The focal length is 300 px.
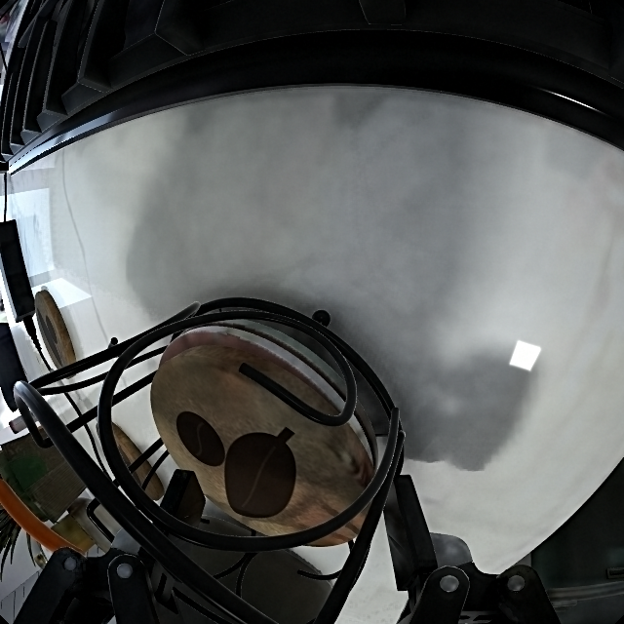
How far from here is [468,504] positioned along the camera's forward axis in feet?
0.318

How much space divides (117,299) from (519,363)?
194mm

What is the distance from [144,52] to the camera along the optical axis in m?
0.067

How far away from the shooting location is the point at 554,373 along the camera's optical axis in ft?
0.229

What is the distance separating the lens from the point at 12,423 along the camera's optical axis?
46.6cm

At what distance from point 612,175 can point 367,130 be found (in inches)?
2.88

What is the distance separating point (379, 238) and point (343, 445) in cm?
5.8

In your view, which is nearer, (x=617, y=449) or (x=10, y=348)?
(x=617, y=449)

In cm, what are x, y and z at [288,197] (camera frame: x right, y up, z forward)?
(-0.7, 3.6, 8.9)

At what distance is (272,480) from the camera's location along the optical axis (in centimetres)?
9.2

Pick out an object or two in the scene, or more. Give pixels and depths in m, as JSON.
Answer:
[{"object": "coaster holder", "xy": [125, 517], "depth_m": 0.026}, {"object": "brown coaster", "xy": [63, 352], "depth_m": 0.214}]

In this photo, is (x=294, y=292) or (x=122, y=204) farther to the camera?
(x=122, y=204)

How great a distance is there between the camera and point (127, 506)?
2.7 cm

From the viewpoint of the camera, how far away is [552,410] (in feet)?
0.238

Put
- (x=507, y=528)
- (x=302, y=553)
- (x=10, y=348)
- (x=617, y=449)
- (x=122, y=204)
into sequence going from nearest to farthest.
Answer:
(x=617, y=449)
(x=507, y=528)
(x=122, y=204)
(x=302, y=553)
(x=10, y=348)

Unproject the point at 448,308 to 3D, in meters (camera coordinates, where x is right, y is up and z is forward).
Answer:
(0.039, 0.001, 0.079)

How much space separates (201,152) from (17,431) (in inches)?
35.98

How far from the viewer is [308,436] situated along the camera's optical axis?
7.7cm
